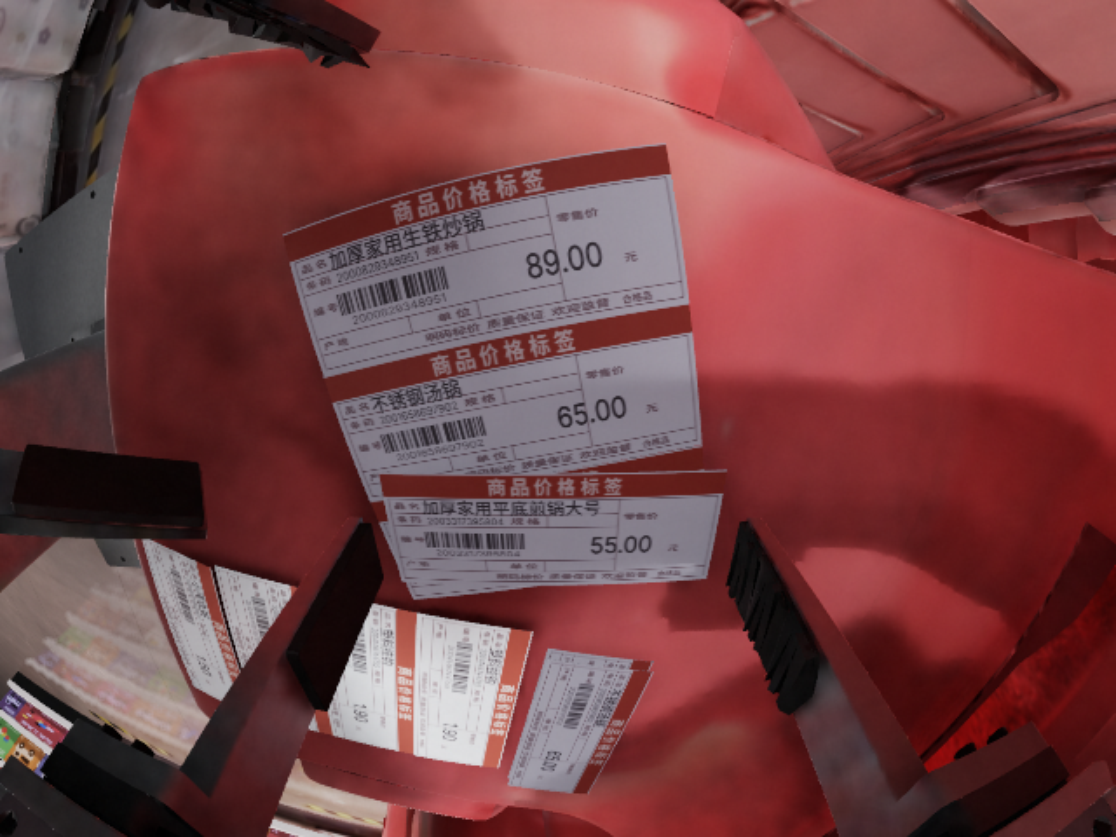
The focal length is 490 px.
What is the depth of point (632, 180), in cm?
10.0
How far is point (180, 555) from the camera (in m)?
0.135
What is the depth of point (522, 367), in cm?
11.7
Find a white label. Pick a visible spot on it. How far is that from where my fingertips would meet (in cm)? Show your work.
Where the fingertips would meet: pixel (554, 556), depth ≈ 12.2 cm
White label: pixel (506, 532), depth ≈ 13.2 cm
Forward = object depth - fingertip depth = 13.2 - 12.2 = 1.0 cm
Right of the fingertips ≈ -1.3 cm
Down from the fingertips ≈ -0.4 cm
Distance = sqrt(forward^2 + right^2 + down^2) = sqrt(1.0^2 + (-1.3)^2 + (-0.4)^2) = 1.7 cm
